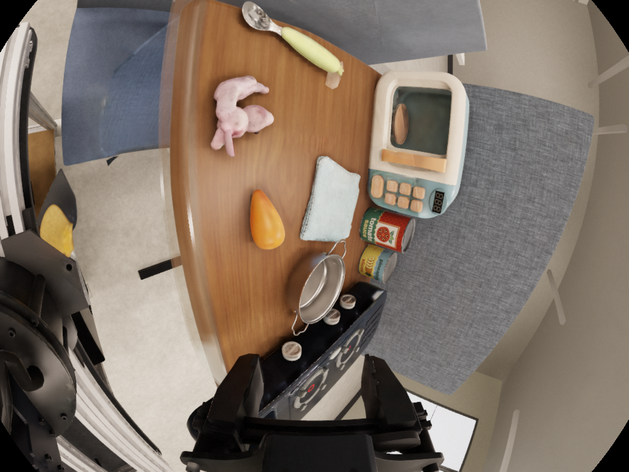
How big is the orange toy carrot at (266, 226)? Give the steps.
Real size: about 5.7 cm
Edges: (257, 189), (272, 248)
Size in the image = sqrt((272 - 257)^2 + (248 - 189)^2) = 61 px
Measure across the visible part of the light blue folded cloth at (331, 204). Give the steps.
Real size: about 10.6 cm
Edges: (323, 241), (340, 166)
Size in the image = sqrt((340 - 323)^2 + (241 - 166)^2) = 77 px
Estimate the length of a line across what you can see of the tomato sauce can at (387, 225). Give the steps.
Real size: about 6.2 cm
Edges: (382, 246), (391, 212)
Size in the image = sqrt((391 - 382)^2 + (246 - 212)^2) = 35 px
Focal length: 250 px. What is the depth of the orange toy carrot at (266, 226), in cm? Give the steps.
Depth = focal length * real size / size in the image = 250 * 5.7 / 61 = 23.4 cm
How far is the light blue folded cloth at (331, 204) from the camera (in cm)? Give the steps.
Depth = focal length * real size / size in the image = 250 * 10.6 / 77 = 34.4 cm
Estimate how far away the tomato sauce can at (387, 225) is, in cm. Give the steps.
Depth = focal length * real size / size in the image = 250 * 6.2 / 35 = 44.3 cm
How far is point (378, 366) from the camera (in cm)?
10.5
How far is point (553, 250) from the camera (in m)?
0.302
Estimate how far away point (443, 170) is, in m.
0.312
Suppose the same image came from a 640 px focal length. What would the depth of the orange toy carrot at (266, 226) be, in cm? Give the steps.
Depth = focal length * real size / size in the image = 640 * 5.7 / 61 = 59.8 cm
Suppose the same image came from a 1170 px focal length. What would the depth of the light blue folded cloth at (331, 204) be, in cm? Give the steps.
Depth = focal length * real size / size in the image = 1170 * 10.6 / 77 = 161.1 cm
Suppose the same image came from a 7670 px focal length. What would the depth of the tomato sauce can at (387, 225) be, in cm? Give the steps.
Depth = focal length * real size / size in the image = 7670 * 6.2 / 35 = 1358.7 cm
